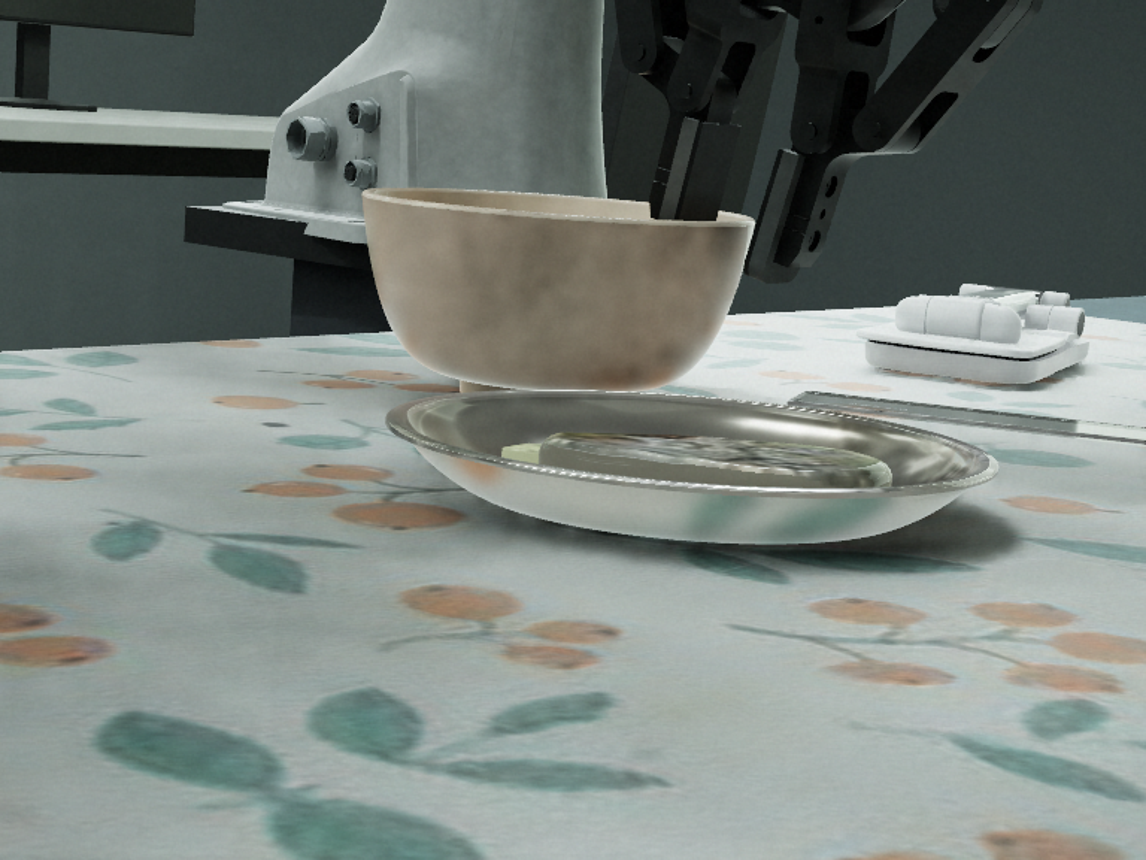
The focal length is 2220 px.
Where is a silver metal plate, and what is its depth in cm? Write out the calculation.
Location: (797, 517)
Edges: (414, 446), (966, 489)
Apparent span = sqrt((966 - 414)**2 + (489 - 446)**2) = 554 px
Actual span ~ 11.8 cm
Distance from the camera = focal length * actual span / apparent span = 2220 * 11.8 / 554 = 47.3 cm
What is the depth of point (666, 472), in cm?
50.1
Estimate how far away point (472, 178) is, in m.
1.11
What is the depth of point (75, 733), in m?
0.31
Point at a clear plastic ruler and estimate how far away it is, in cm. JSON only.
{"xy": [1036, 427], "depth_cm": 67.7}
